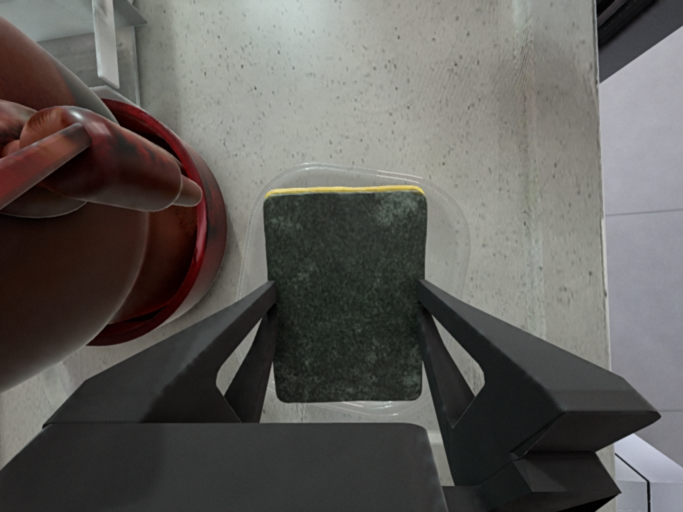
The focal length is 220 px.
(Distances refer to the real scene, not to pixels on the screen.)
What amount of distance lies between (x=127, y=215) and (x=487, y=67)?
0.26 metres

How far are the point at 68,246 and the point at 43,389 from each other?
9.54 inches

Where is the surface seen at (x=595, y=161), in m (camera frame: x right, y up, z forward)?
(0.185, 0.069, 0.157)

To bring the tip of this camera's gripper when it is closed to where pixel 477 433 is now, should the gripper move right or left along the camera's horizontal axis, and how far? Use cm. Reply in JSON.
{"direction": "right", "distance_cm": 3.7}

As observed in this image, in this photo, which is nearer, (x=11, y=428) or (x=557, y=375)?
(x=557, y=375)

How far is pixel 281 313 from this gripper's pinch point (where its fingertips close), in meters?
0.04

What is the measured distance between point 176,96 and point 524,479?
0.989 ft

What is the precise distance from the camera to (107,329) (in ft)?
0.59

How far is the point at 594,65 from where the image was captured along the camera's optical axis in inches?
6.15

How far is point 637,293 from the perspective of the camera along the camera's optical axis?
2.936ft

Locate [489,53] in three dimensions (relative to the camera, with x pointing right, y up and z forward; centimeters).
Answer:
(11.5, 15.7, 16.9)

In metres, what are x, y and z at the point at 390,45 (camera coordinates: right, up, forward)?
(0.039, 0.169, 0.175)

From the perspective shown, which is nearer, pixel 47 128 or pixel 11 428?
pixel 47 128

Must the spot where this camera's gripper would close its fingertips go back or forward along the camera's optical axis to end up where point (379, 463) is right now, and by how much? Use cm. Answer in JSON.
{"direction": "back", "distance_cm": 8.5}

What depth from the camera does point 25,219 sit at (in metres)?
0.07

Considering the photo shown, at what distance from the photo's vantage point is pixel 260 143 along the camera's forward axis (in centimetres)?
18.5

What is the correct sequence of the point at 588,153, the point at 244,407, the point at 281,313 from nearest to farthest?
1. the point at 244,407
2. the point at 281,313
3. the point at 588,153

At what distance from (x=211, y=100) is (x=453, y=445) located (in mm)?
277

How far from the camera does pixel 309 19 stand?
18.0cm

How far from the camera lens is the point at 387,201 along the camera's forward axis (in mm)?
100

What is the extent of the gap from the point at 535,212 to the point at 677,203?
1.42 metres

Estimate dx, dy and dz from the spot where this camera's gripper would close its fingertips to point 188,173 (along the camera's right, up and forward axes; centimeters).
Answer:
(-11.3, 7.5, 3.9)

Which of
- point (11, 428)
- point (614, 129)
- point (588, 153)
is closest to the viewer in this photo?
point (588, 153)

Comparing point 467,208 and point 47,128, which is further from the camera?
point 467,208

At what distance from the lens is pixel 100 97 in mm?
164

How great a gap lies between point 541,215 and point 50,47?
44.2 centimetres

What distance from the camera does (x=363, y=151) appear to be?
0.18 metres
